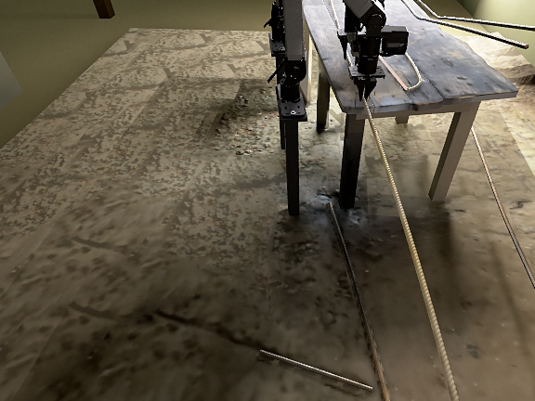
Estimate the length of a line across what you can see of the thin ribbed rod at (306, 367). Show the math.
Real size ~ 34.2 cm
Edges: (260, 351), (372, 390)
Size in the image = sqrt((372 - 260)**2 + (390 - 351)**2) = 119 px
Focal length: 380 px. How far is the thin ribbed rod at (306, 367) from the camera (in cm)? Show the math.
Depth = focal length * real size / size in the image = 380 * 34.2 / 119 = 109.2 cm
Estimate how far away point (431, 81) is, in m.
1.316
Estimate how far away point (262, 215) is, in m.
1.571
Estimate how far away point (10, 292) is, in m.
1.330
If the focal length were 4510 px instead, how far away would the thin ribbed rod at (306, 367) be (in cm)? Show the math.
Depth = focal length * real size / size in the image = 4510 * 34.2 / 119 = 1296.2 cm
